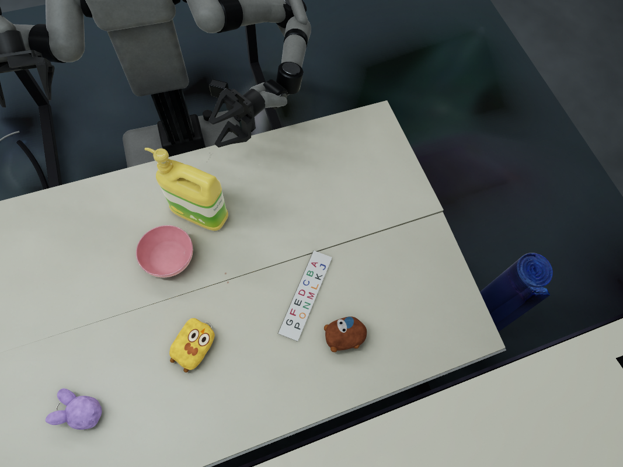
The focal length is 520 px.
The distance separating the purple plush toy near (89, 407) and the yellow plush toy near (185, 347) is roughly 0.2 meters.
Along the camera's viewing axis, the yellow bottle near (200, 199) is 1.2 meters out.
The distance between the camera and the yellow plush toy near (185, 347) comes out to 1.2 meters.
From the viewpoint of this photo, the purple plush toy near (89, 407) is 1.1 meters away.
